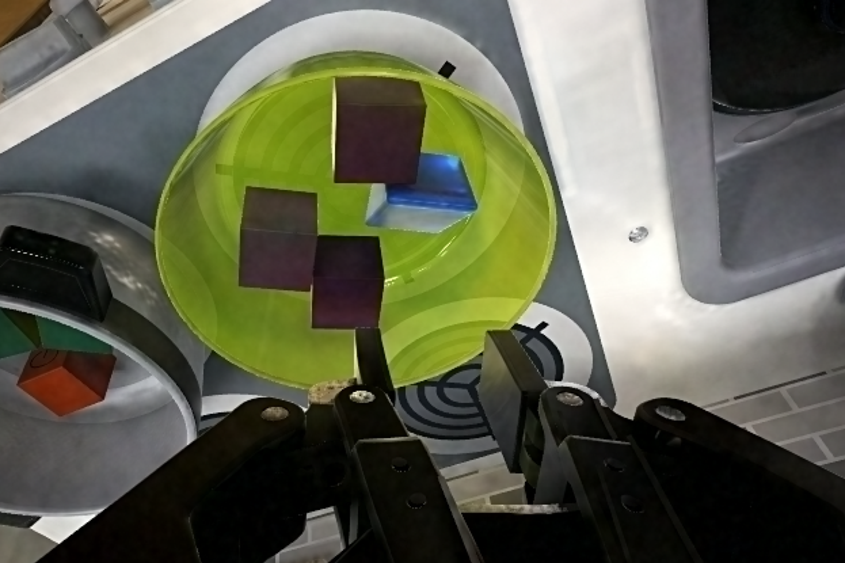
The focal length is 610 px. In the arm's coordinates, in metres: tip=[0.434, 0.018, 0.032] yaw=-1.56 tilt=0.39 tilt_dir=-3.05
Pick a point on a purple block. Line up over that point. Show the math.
Purple block: pixel (282, 248)
Spot straight below the gripper: (402, 225)
Gap right in the image ≈ -0.042 m
Gap up in the image ≈ 0.001 m
Image right, in the arm's axes = (cos(yaw), sin(yaw)) = (cos(-1.56), sin(-1.56)) = (0.011, -1.000)
Image up, in the arm's axes = (-sin(yaw), cos(yaw)) = (1.000, 0.011)
Move = gap right × image right + gap up × image up = -0.042 × (0.011, -1.000) + 0.001 × (1.000, 0.011) = (0.001, 0.042) m
Goal = tip + move = (0.434, 0.018) + (0.001, 0.042) = (0.435, 0.060) m
Distance to move = √(0.001² + 0.042²) = 0.042 m
Lined up already (within 0.02 m)? 0.042 ≥ 0.02, so no
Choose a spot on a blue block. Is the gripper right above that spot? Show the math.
Blue block: pixel (421, 209)
Spot straight below the gripper: (402, 225)
Gap right in the image ≈ 0.002 m
Gap up in the image ≈ 0.019 m
Image right, in the arm's axes = (cos(yaw), sin(yaw)) = (cos(-1.56), sin(-1.56)) = (0.011, -1.000)
Image up, in the arm's axes = (-sin(yaw), cos(yaw)) = (1.000, 0.011)
Move = gap right × image right + gap up × image up = 0.002 × (0.011, -1.000) + 0.019 × (1.000, 0.011) = (0.019, -0.002) m
Goal = tip + move = (0.434, 0.018) + (0.019, -0.002) = (0.453, 0.016) m
Distance to move = √(0.019² + (-0.002)²) = 0.019 m
Lined up (within 0.02 m)? 0.019 < 0.02, so yes
